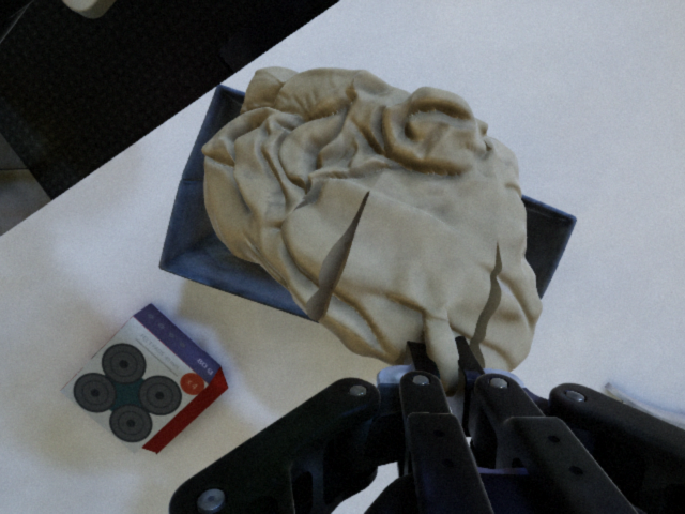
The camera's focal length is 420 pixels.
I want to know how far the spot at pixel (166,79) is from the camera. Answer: 117 cm
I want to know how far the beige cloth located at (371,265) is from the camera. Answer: 16 cm
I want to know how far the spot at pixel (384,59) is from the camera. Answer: 41 cm
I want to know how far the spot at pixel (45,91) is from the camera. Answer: 118 cm
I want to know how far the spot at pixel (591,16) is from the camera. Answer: 40 cm
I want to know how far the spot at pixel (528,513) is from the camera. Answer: 8 cm
